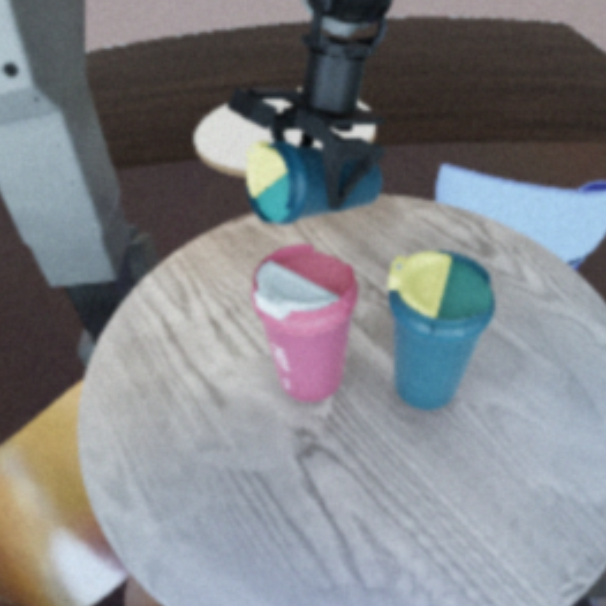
The estimated depth of the dark teal cup near 372,183 from the camera is 22.4 inches.
The offset in depth of the surface at 107,298 relative to the surface at 312,365 is 26.1 inches.
Measured point to point, the pink cup near 298,362 and the surface at 312,365 are 0.5 inches apart.
Relative to the camera, the pink cup near 298,362 sits at a depth of 17.6 inches.
The surface at 480,183 appears at a camera distance of 50.9 inches.
